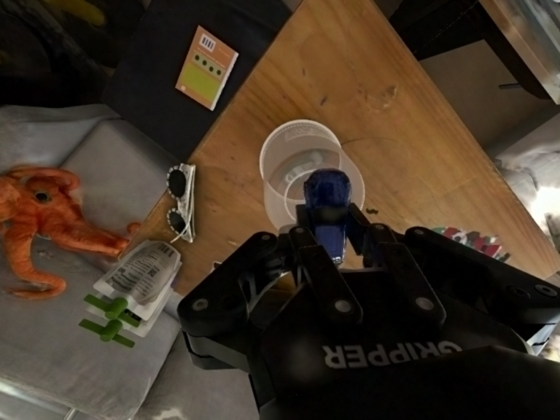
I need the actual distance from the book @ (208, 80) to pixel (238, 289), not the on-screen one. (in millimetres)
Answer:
819 millimeters.
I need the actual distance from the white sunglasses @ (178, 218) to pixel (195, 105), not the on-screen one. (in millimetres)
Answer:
591 millimeters.
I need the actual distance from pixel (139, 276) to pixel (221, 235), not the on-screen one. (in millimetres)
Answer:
120 millimeters.
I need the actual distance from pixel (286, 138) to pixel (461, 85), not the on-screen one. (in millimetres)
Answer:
1349 millimeters.
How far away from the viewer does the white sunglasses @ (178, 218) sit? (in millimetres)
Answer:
334 millimeters.
